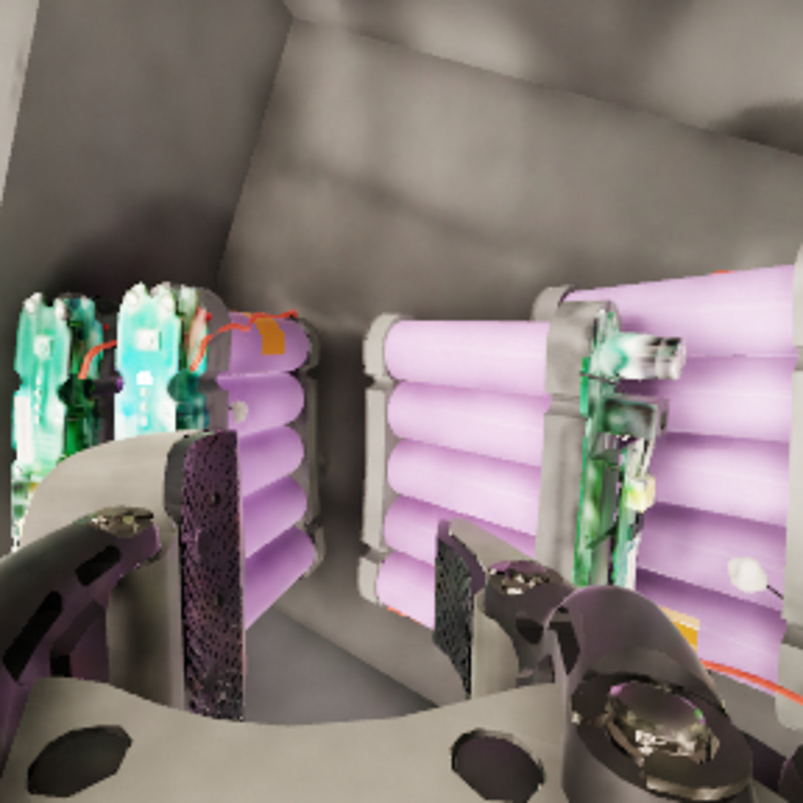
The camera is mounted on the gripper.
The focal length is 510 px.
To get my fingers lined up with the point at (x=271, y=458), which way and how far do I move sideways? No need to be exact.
0.03 meters left to line up with the point at (x=271, y=458).
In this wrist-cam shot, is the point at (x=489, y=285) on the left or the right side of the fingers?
My answer: right.
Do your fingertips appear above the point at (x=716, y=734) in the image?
Yes.
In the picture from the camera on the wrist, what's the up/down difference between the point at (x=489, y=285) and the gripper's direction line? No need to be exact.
Just 0.07 meters up.
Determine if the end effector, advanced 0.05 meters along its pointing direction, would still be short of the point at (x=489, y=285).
yes
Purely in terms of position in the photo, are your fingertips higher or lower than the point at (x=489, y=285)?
In the photo, the fingertips appear lower than the point at (x=489, y=285).
